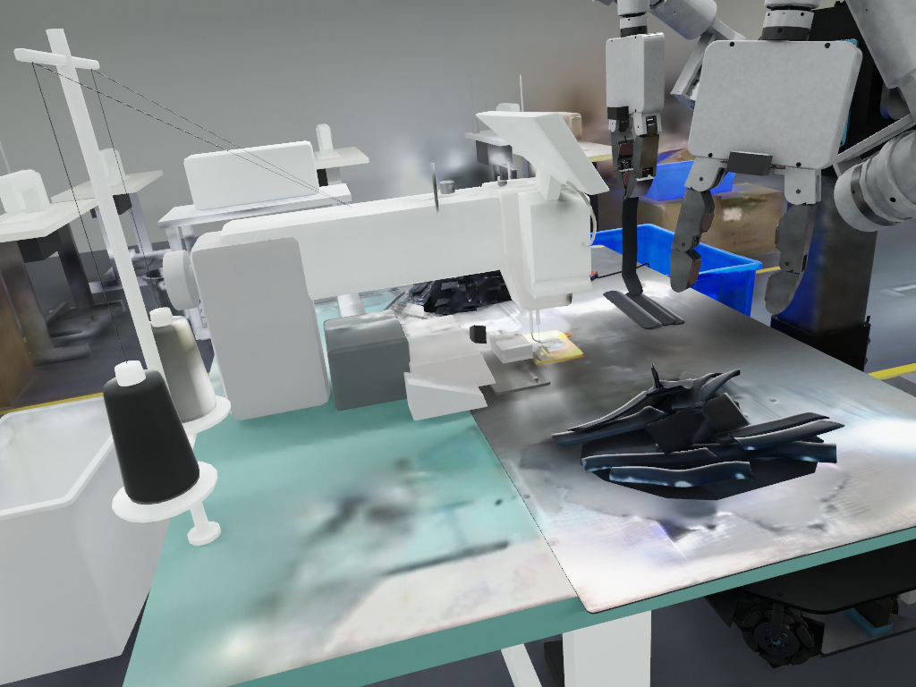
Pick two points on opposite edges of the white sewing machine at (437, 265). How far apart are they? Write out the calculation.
Physical size ≈ 56.2 cm
Edge pixels: (209, 331), (590, 222)
Size in the image = √((590 - 209)² + (331 - 222)²) = 396 px
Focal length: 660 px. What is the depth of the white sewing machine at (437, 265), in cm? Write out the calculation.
Depth = focal length · physical size / size in the image = 660 · 56.2 / 396 = 93.7 cm
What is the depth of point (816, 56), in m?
0.683
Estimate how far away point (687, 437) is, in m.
0.795
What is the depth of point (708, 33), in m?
1.534
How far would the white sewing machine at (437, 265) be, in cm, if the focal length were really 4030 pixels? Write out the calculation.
Depth = focal length · physical size / size in the image = 4030 · 56.2 / 396 = 571.9 cm
